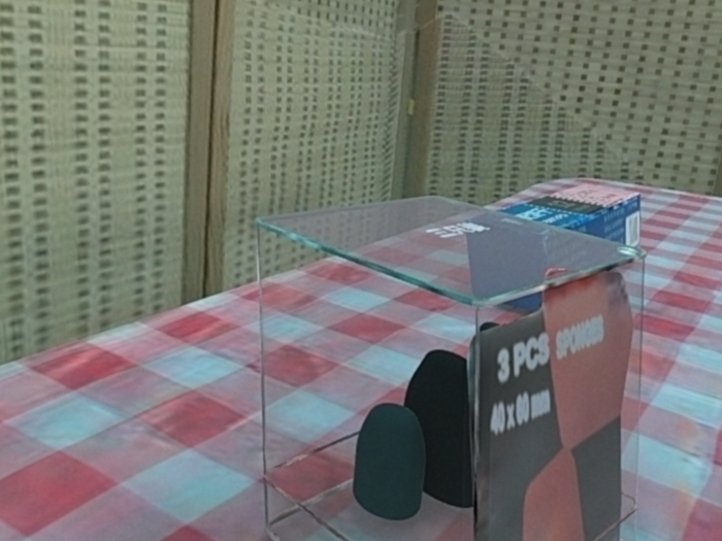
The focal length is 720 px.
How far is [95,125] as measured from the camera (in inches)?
24.15

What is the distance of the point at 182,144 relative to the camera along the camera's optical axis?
70.1 cm

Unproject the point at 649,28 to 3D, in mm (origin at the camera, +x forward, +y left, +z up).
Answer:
(987, -418, 352)

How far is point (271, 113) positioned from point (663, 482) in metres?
0.670

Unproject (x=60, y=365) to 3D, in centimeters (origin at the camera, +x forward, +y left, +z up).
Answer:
(31.7, 12.7, -3.8)

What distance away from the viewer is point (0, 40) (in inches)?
20.79

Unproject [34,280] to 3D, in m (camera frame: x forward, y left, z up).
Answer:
(0.605, 0.266, -0.005)

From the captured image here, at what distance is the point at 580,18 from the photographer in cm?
101.0

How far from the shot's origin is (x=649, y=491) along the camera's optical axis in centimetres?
25.7

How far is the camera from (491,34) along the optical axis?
105.8 centimetres

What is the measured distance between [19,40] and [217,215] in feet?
0.917

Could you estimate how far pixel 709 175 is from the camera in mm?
1018

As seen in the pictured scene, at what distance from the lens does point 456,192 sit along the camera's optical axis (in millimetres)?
1148

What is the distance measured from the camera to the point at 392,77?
1099mm
